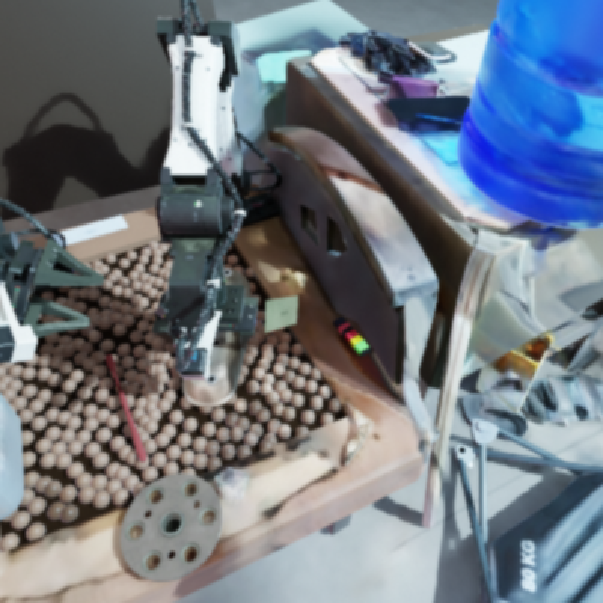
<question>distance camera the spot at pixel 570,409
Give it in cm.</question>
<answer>121.1</answer>
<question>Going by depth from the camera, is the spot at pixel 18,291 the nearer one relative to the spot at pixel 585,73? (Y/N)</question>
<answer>N</answer>
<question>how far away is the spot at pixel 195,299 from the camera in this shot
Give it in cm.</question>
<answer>58.1</answer>
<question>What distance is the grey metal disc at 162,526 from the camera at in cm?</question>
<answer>64.1</answer>
